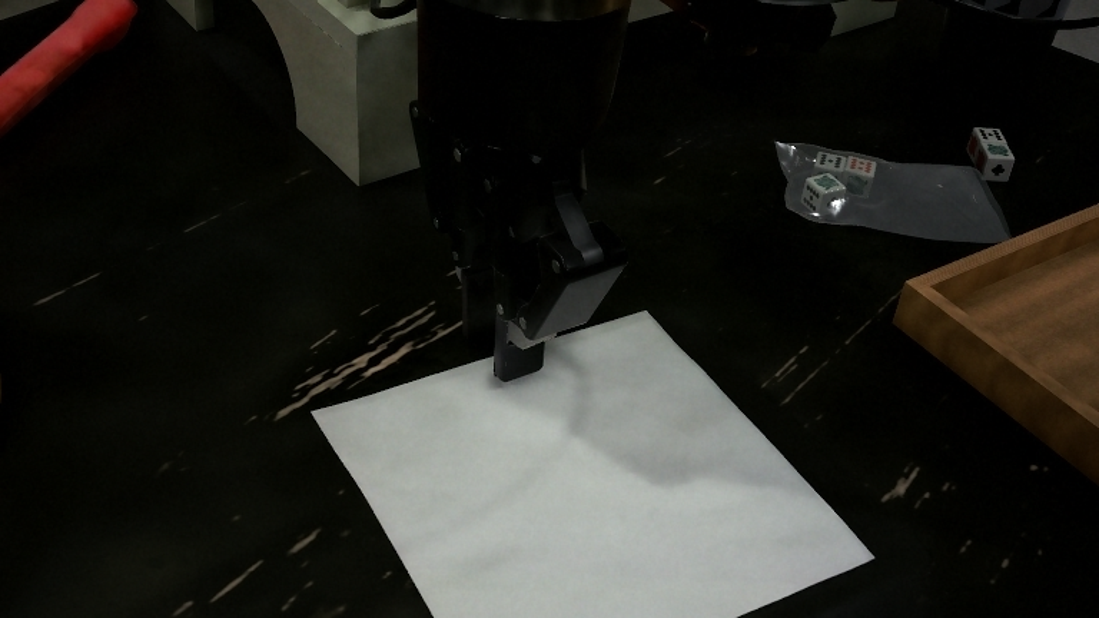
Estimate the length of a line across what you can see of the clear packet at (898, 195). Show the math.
True size: about 11.4 cm
Opposite edges: (787, 180), (1001, 209)
Size in pixels = sqrt((1001 - 787)^2 + (209 - 180)^2) = 216 px
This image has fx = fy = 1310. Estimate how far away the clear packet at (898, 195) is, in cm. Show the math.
Distance = focal length * true size / size in pixels = 1310 * 11.4 / 216 = 69.1 cm
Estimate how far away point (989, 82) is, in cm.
78.3
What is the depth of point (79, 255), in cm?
61.6
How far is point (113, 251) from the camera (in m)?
0.621
